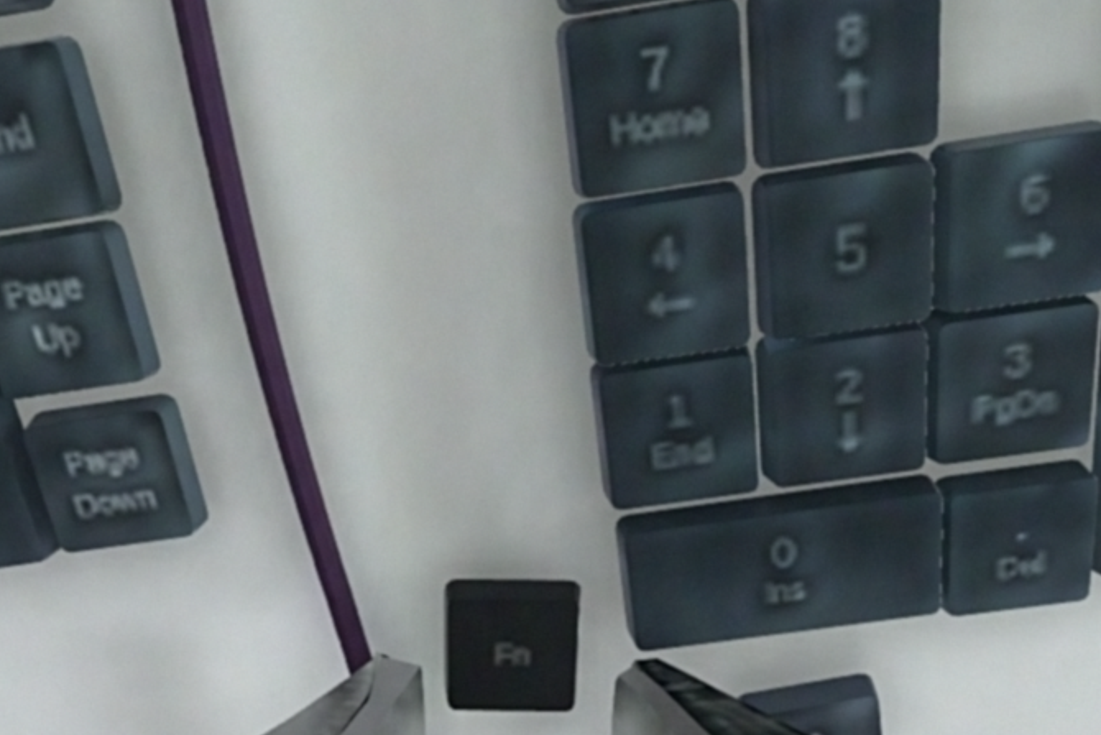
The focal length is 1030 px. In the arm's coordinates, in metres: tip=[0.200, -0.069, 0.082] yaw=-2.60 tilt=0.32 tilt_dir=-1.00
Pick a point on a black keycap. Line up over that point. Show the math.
Black keycap: at (518, 637)
Going straight down, the gripper lands at: (510, 597)
Error right in the image: about 0.001 m
Error up in the image: about -0.005 m
Image right, in the arm's axes = (cos(yaw), sin(yaw)) = (cos(-2.60), sin(-2.60)) = (-0.857, -0.516)
Image up, in the arm's axes = (-sin(yaw), cos(yaw)) = (0.516, -0.857)
Move = error right * image right + error up * image up = 0.001 * (-0.857, -0.516) + (-0.005) * (0.516, -0.857) = (-0.003, 0.004) m
Target = tip + move = (0.200, -0.069) + (-0.003, 0.004) = (0.197, -0.065) m
Distance to move = sqrt((-0.003)^2 + 0.004^2) = 0.005 m
Lined up before the move (within 0.02 m)? 0.005 < 0.02, so yes
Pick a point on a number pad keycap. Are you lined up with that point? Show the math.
Number pad keycap: at (860, 66)
Going straight down, the gripper lands at: (510, 597)
Error right in the image: about 0.030 m
Error up in the image: about 0.054 m
Image right, in the arm's axes = (cos(yaw), sin(yaw)) = (cos(-2.60), sin(-2.60)) = (-0.857, -0.516)
Image up, in the arm's axes = (-sin(yaw), cos(yaw)) = (0.516, -0.857)
Move = error right * image right + error up * image up = 0.030 * (-0.857, -0.516) + 0.054 * (0.516, -0.857) = (0.002, -0.062) m
Target = tip + move = (0.200, -0.069) + (0.002, -0.062) = (0.202, -0.131) m
Distance to move = sqrt(0.002^2 + (-0.062)^2) = 0.062 m
Lined up (within 0.02 m)? 0.062 >= 0.02, so no
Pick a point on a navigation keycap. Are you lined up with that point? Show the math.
Navigation keycap: at (40, 301)
Going straight down, the gripper lands at: (510, 597)
Error right in the image: about -0.047 m
Error up in the image: about 0.033 m
Image right, in the arm's axes = (cos(yaw), sin(yaw)) = (cos(-2.60), sin(-2.60)) = (-0.857, -0.516)
Image up, in the arm's axes = (-sin(yaw), cos(yaw)) = (0.516, -0.857)
Move = error right * image right + error up * image up = -0.047 * (-0.857, -0.516) + 0.033 * (0.516, -0.857) = (0.057, -0.004) m
Target = tip + move = (0.200, -0.069) + (0.057, -0.004) = (0.257, -0.073) m
Distance to move = sqrt(0.057^2 + (-0.004)^2) = 0.057 m
Lined up (within 0.02 m)? 0.057 >= 0.02, so no
